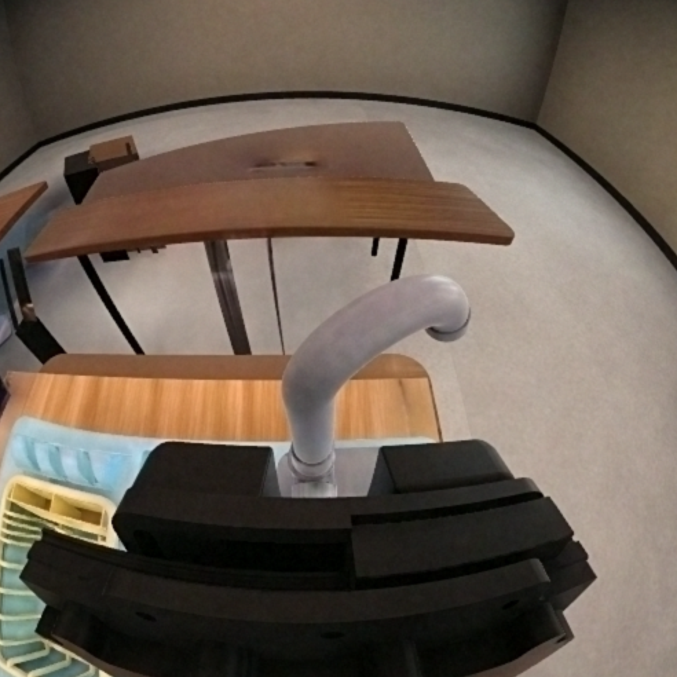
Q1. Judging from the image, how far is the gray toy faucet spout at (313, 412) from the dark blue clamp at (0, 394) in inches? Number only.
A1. 19.7

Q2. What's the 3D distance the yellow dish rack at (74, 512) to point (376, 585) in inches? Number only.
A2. 12.2

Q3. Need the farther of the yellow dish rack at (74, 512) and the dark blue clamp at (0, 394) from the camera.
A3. dark blue clamp

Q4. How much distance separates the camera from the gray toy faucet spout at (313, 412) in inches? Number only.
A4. 4.4

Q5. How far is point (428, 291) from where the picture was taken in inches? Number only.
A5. 4.3

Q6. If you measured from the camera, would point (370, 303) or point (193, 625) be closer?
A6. point (193, 625)

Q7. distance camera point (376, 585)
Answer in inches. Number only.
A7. 1.2

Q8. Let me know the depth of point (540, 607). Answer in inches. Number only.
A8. 1.1

